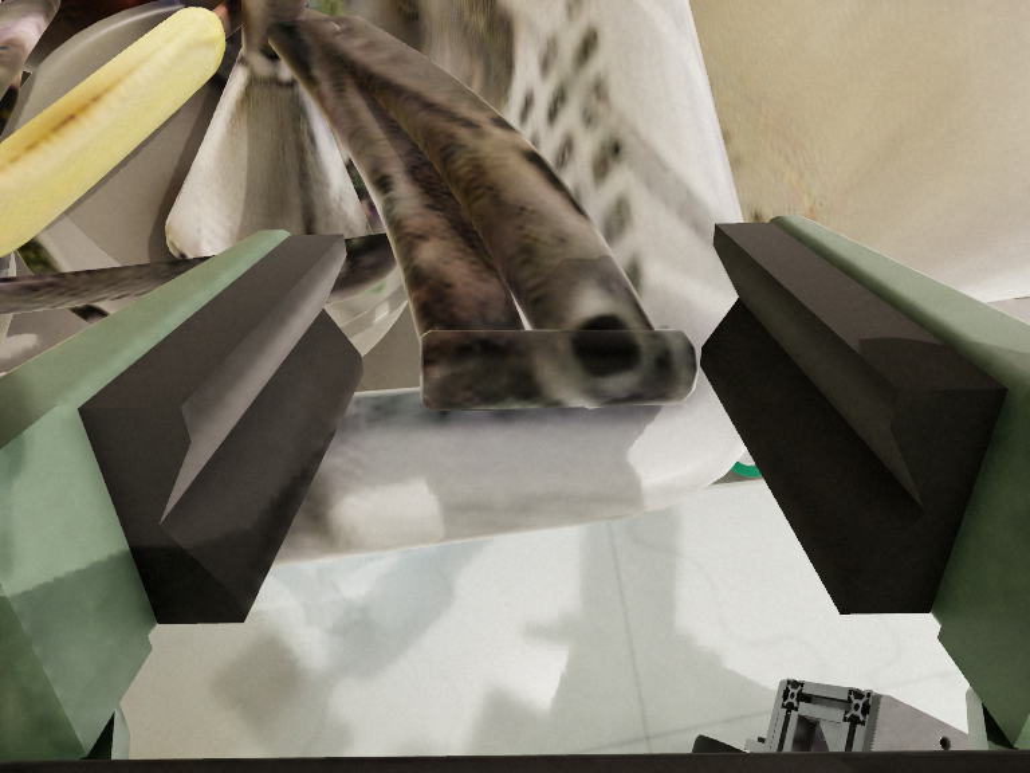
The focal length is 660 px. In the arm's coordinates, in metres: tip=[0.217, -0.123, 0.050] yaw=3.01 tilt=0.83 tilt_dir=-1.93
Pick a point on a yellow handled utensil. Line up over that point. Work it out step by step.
Yellow handled utensil: at (170, 67)
Where the gripper would land: (516, 319)
Gap right in the picture ≈ -0.083 m
Gap up in the picture ≈ 0.101 m
Picture right, in the arm's axes = (cos(yaw), sin(yaw)) = (cos(3.01), sin(3.01)) = (-0.991, 0.131)
Picture up, in the arm's axes = (-sin(yaw), cos(yaw)) = (-0.131, -0.991)
Move = gap right × picture right + gap up × picture up = -0.083 × (-0.991, 0.131) + 0.101 × (-0.131, -0.991) = (0.069, -0.111) m
New position = tip + move = (0.217, -0.123) + (0.069, -0.111) = (0.286, -0.234) m
Length of the move = √(0.069² + (-0.111)²) = 0.131 m
Lined up before moving (within 0.02 m)? 0.131 ≥ 0.02, so no
